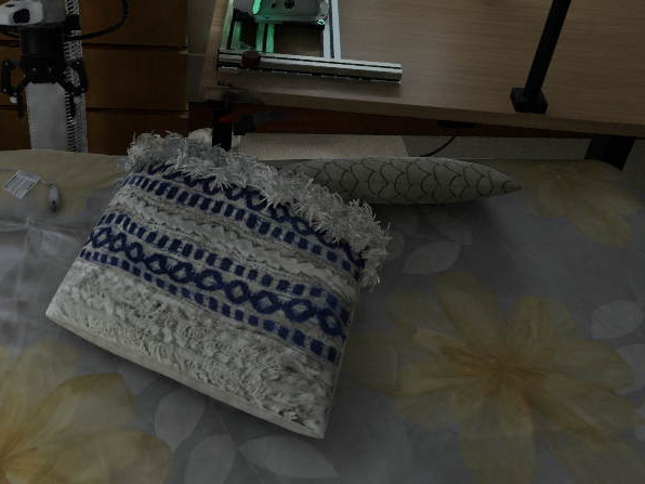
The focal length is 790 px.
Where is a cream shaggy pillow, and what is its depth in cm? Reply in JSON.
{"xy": [219, 251], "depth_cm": 114.2}
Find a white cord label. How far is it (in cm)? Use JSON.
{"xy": [23, 180], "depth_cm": 147.7}
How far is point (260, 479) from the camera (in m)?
1.025
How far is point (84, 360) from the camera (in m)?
1.141
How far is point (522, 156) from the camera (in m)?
2.856
